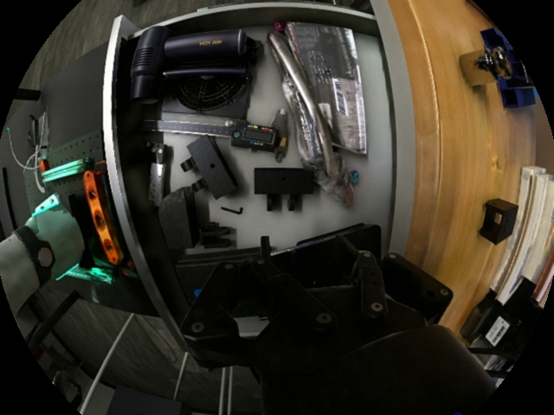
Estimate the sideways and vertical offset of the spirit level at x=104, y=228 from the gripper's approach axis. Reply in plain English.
The in-plane displacement from the gripper axis to the spirit level at x=104, y=228 amounts to 36.3 centimeters to the left and 4.5 centimeters down.
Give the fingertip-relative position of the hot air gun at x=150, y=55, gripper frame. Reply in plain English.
That's 17.5 centimeters to the left, 21.4 centimeters up and 6.2 centimeters forward.
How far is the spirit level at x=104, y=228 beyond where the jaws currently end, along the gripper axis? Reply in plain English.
Close to 13.6 centimeters.
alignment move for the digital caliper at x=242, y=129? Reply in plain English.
Slide 5.9 centimeters to the left and 10.8 centimeters up.
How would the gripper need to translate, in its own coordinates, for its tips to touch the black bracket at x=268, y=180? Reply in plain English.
Should be 2.6 centimeters to the left, 4.1 centimeters up and 9.0 centimeters forward.
